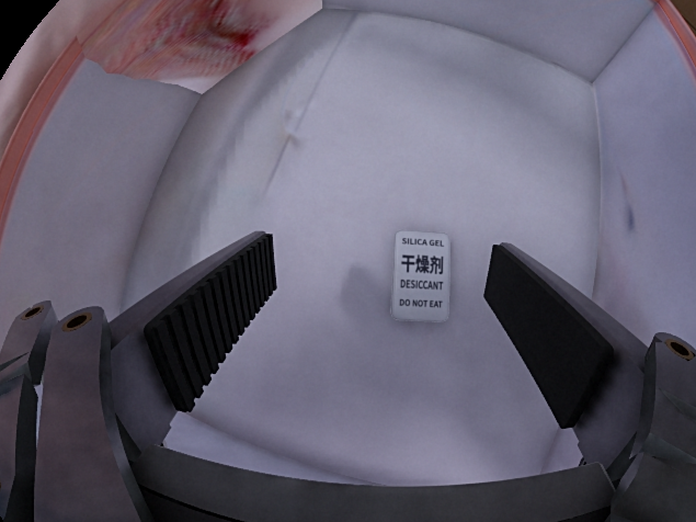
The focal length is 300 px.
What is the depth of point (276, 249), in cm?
15.0
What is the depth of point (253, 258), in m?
0.082
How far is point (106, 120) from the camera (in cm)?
9.3
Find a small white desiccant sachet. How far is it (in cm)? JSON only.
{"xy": [418, 298], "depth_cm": 14.3}
